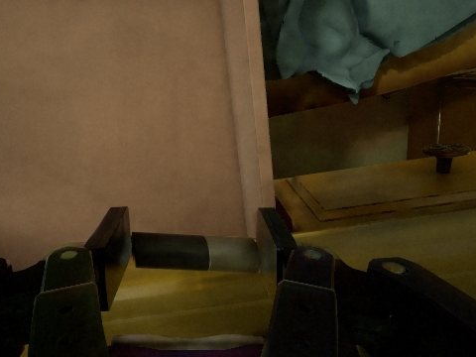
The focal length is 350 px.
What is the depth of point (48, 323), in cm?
6.1
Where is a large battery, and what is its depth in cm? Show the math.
Pixel: (143, 252)
Edges: (131, 249), (259, 255)
Apparent span = sqrt((259 - 131)^2 + (255 - 249)^2) = 128 px
Real span: about 4.7 cm
Distance from the camera = focal length * real span / apparent span = 350 * 4.7 / 128 = 12.9 cm
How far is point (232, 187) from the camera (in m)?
0.35
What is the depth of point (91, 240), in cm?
10.8
